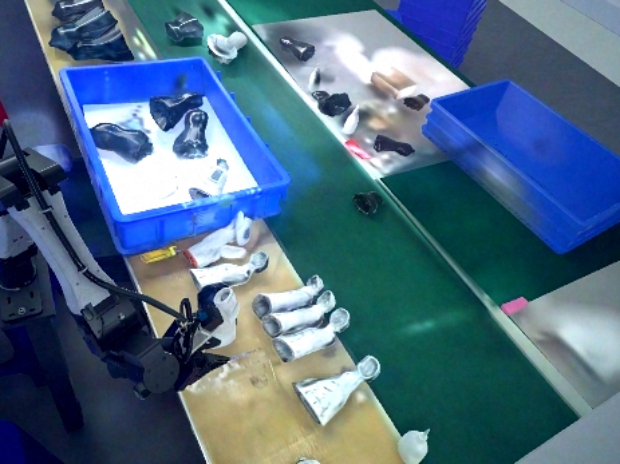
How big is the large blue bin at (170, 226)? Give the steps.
Physical size ~ 43.0 cm
Opposite edges: (85, 166), (250, 118)
Size in the image = sqrt((250 - 85)**2 + (166 - 118)**2) = 172 px
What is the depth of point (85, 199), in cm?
202.3
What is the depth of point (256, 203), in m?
1.248
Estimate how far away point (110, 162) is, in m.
1.329
